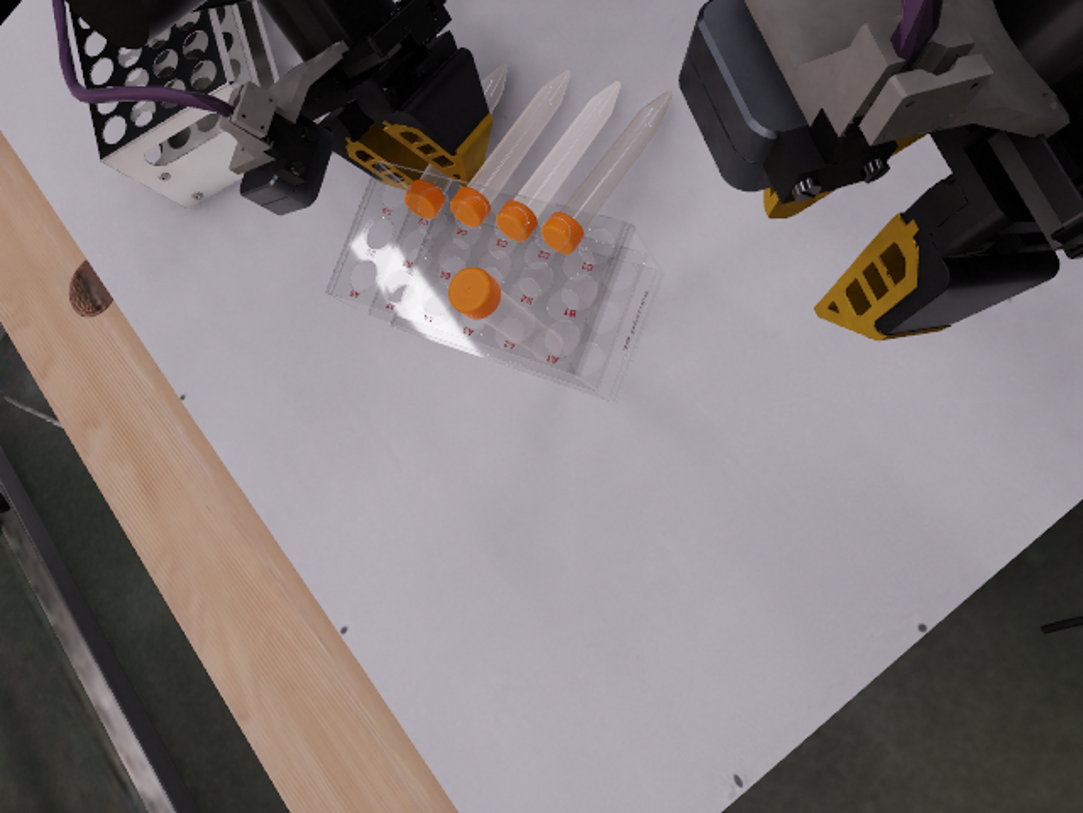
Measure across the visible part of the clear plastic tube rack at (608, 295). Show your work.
Physical size ≈ 16.6 cm
Opposite edges: (353, 221), (646, 321)
Apparent size = √((646 - 353)² + (321 - 221)²) = 310 px
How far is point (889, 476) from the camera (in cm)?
39.4
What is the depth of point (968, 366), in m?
0.390
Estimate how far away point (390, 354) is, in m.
0.503
